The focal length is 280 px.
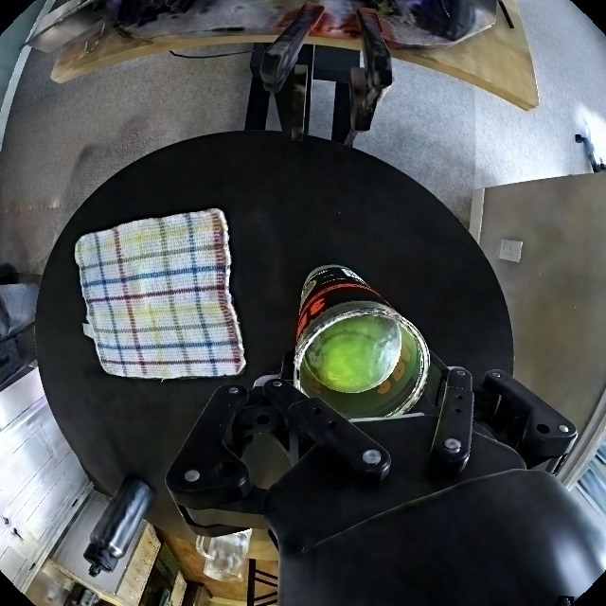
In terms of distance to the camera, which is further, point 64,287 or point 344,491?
point 64,287

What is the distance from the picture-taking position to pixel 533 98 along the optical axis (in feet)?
0.65

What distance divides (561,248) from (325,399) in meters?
0.86

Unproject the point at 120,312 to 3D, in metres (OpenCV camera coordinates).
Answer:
(-0.297, 0.016, 0.387)

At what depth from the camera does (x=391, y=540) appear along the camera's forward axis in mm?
30

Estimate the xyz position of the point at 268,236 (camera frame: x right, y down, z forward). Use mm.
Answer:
(-46, -89, 363)

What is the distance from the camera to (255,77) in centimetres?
82.1

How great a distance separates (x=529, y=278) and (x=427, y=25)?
0.83 meters

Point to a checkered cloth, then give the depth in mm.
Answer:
(154,310), 386 mm

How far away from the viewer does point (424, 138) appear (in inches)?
38.62

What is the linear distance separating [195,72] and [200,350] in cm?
127.4

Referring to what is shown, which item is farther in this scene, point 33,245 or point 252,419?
point 33,245

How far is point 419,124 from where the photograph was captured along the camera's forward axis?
964 mm

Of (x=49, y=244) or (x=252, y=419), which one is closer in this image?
(x=252, y=419)

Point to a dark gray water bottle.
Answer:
[122, 527]

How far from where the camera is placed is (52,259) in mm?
367

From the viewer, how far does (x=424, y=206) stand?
0.35m

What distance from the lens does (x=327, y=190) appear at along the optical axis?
34.7 cm

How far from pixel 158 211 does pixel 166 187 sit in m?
0.04
